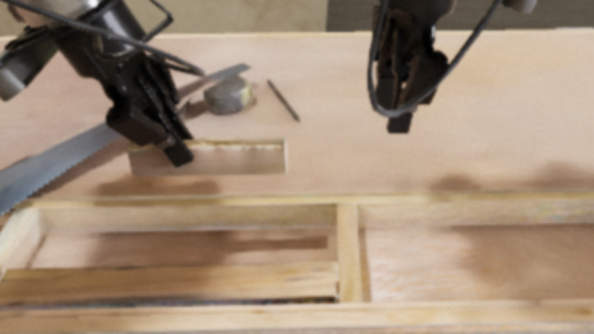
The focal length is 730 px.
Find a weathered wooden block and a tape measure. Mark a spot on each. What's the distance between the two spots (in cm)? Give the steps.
Weathered wooden block: at (248, 158), depth ≈ 76.1 cm
Tape measure: at (225, 97), depth ≈ 99.9 cm
Difference in the image plane ≈ 10.4 cm
Depth difference = 99.9 - 76.1 = 23.8 cm
Straight-line distance = √(difference in the image plane² + depth difference²) = √(10.4² + 23.8²) = 26.0 cm
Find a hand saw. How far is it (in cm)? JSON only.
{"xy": [2, 188], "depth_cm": 84.8}
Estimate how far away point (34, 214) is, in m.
0.832
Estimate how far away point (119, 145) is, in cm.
94.9
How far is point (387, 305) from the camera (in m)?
0.706
